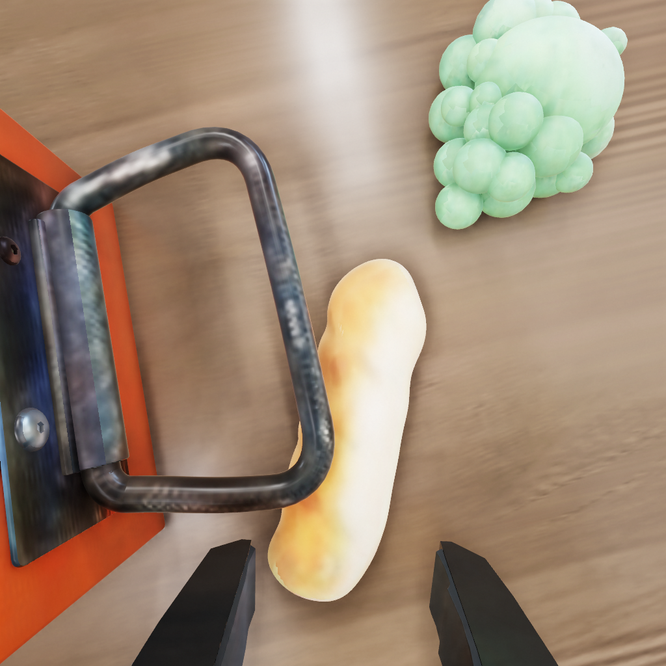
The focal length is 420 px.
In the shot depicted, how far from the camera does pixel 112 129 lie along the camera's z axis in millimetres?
158

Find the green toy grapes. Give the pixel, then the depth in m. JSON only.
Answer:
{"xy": [537, 129], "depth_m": 0.123}

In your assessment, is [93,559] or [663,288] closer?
[93,559]

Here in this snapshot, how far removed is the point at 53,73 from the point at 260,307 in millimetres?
122

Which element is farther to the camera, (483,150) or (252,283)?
(252,283)

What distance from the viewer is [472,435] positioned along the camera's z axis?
142mm

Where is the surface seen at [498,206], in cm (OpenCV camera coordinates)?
(5.4, -4.1, 13.9)

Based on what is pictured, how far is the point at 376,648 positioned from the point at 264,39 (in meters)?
0.217

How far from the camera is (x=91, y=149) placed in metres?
0.157

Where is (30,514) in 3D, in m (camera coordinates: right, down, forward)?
(-0.058, 0.035, 0.081)

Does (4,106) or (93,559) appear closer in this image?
(93,559)

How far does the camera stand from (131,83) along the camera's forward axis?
161 millimetres

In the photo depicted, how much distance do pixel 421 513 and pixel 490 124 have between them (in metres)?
0.123

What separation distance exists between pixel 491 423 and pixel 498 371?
0.018m

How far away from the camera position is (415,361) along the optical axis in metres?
0.128

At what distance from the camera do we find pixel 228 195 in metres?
0.155

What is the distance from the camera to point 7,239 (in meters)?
0.090

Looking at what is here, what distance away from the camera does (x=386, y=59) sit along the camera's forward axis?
161mm
